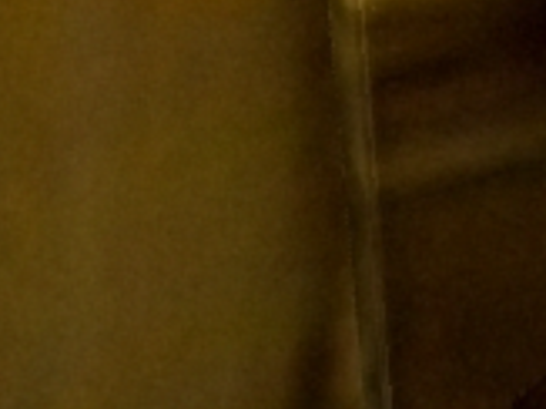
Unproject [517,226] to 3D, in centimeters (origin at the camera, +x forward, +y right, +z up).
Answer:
(62.9, 5.9, -0.5)

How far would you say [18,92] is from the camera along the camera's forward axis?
0.586m

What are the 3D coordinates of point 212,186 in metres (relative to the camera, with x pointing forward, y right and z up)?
(0.627, -0.015, 0.004)

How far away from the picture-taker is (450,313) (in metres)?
0.636

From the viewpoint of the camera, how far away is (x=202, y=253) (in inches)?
25.19

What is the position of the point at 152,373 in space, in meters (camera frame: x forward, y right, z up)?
(0.660, -0.031, -0.043)

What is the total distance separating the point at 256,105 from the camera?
0.616 metres

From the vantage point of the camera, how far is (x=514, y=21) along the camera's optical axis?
1.957 feet

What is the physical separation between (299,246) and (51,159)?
7.9 cm

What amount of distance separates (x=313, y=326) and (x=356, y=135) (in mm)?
82

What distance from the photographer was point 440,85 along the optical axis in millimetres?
598

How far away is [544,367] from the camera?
2.155 ft

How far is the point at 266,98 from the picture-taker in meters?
0.615

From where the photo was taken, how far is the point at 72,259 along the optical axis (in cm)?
62.5
